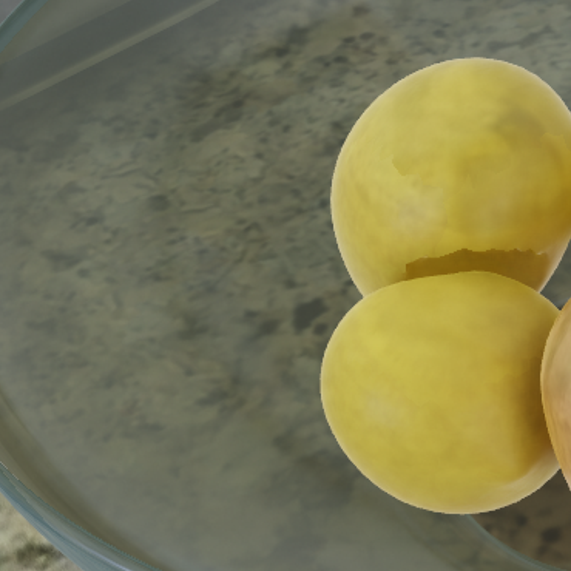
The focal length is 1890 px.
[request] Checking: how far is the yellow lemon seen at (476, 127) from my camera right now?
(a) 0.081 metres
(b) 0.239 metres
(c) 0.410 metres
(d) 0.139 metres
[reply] c
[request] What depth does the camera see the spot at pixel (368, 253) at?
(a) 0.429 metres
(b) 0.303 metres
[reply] a
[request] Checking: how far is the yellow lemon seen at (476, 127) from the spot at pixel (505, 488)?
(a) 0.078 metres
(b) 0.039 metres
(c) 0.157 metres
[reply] a
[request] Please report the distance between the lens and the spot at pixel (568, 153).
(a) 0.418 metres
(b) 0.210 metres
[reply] a
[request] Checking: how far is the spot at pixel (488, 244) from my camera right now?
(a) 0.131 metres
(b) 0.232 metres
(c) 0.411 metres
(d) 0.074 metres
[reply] c
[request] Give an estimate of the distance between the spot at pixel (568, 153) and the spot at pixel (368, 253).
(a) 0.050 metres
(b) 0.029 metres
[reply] a
